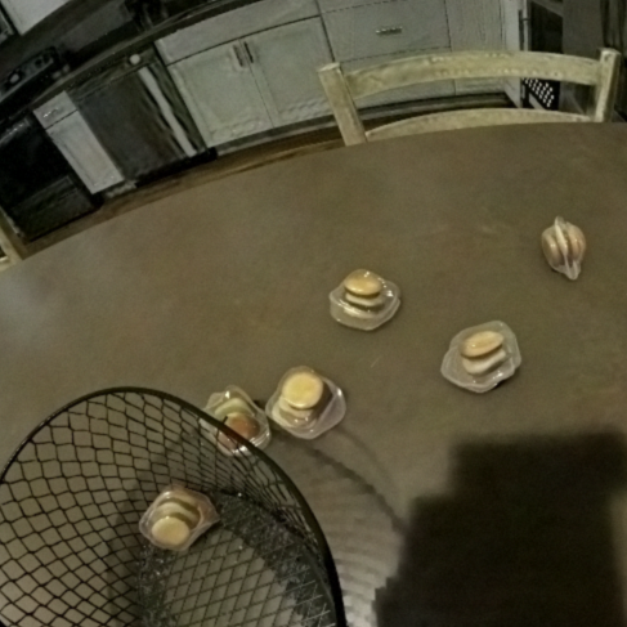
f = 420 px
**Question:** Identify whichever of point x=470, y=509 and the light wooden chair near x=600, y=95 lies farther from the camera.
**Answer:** the light wooden chair near x=600, y=95

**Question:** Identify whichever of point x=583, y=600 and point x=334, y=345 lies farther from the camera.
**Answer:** point x=334, y=345

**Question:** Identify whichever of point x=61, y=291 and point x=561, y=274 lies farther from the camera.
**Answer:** point x=61, y=291

